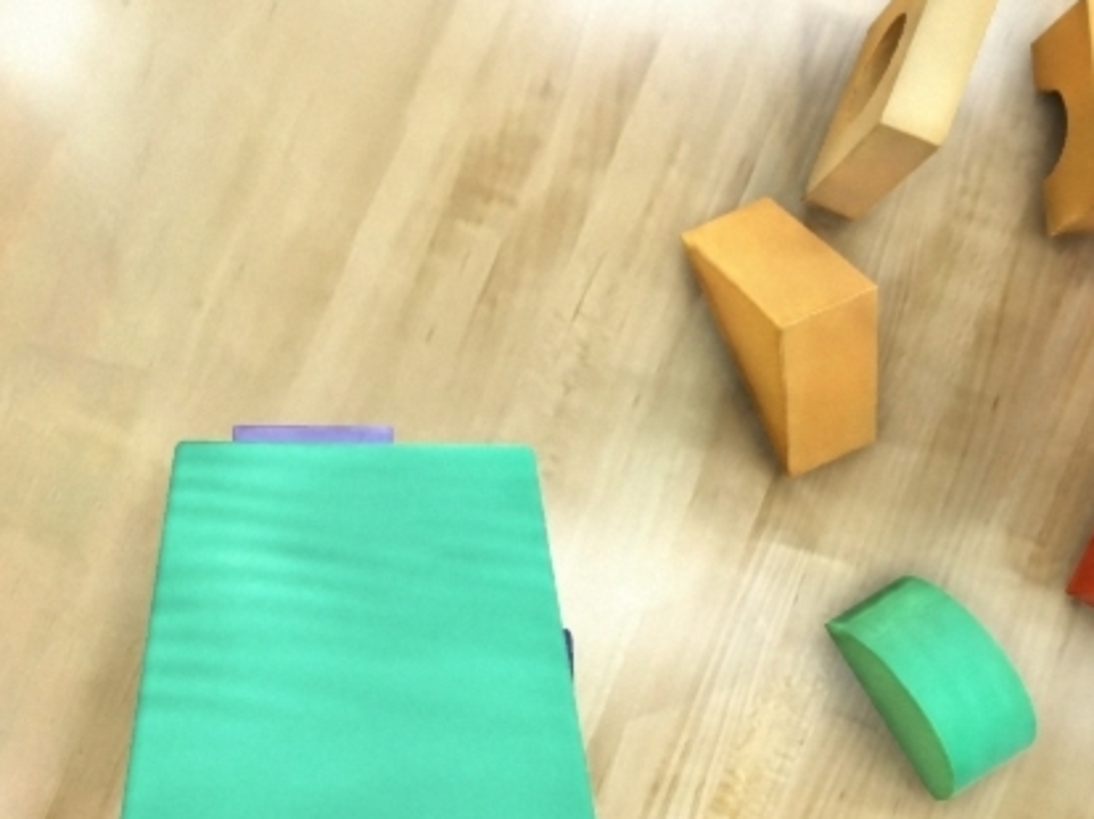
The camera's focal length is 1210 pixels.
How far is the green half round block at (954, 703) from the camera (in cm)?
43.4
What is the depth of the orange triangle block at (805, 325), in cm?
46.4
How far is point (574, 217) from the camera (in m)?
0.470
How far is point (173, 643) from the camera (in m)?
0.103
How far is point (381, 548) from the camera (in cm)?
11.2
